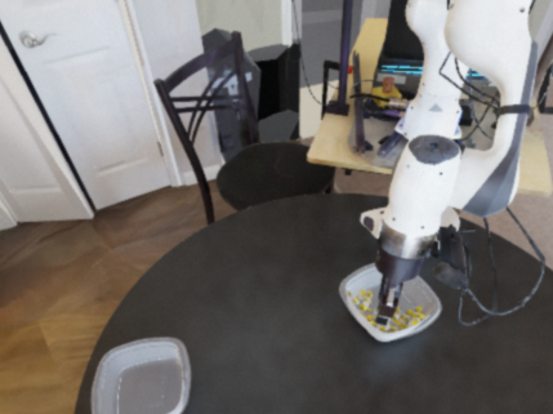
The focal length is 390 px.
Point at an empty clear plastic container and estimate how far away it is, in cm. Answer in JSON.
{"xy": [130, 397], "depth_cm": 75.1}
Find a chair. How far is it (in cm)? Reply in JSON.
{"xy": [252, 179], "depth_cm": 163.5}
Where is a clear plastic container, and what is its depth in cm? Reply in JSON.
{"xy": [427, 299], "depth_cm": 79.5}
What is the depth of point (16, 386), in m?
1.601
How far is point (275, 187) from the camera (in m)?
1.599
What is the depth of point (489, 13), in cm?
55.2
